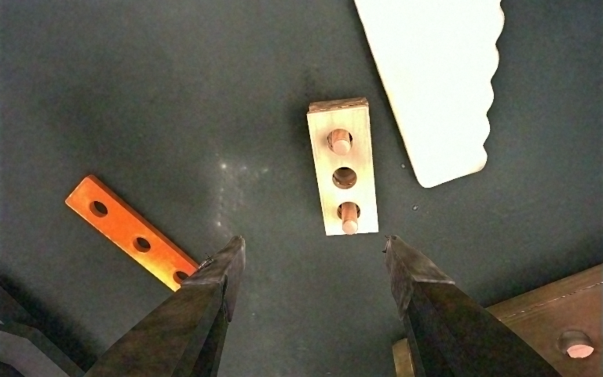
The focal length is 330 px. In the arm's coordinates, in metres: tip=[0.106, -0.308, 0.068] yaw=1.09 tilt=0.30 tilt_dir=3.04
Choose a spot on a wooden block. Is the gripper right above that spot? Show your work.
Wooden block: pixel (356, 127)
Going straight down, the gripper lands at: (321, 185)
Error right in the picture ~ 0.015 m
Error up in the picture ~ 0.032 m
Picture right, in the arm's axes = (cos(yaw), sin(yaw)) = (cos(1.09), sin(1.09)) = (0.462, 0.887)
Picture up, in the arm's axes = (-sin(yaw), cos(yaw)) = (-0.887, 0.462)
Move = error right * picture right + error up * picture up = 0.015 * (0.462, 0.887) + 0.032 * (-0.887, 0.462) = (-0.021, 0.028) m
Goal = tip + move = (0.106, -0.308) + (-0.021, 0.028) = (0.085, -0.280) m
Distance to move = sqrt((-0.021)**2 + 0.028**2) = 0.035 m
Lined up (within 0.02 m)? 0.035 >= 0.02, so no
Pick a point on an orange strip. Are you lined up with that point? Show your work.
Orange strip: pixel (162, 265)
Going straight down, the gripper lands at: (321, 185)
Error right in the picture ~ -0.111 m
Error up in the picture ~ -0.076 m
Picture right, in the arm's axes = (cos(yaw), sin(yaw)) = (cos(1.09), sin(1.09)) = (0.462, 0.887)
Picture up, in the arm's axes = (-sin(yaw), cos(yaw)) = (-0.887, 0.462)
Move = error right * picture right + error up * picture up = -0.111 * (0.462, 0.887) + (-0.076) * (-0.887, 0.462) = (0.016, -0.134) m
Goal = tip + move = (0.106, -0.308) + (0.016, -0.134) = (0.122, -0.442) m
Distance to move = sqrt(0.016**2 + (-0.134)**2) = 0.135 m
Lined up (within 0.02 m)? 0.135 >= 0.02, so no
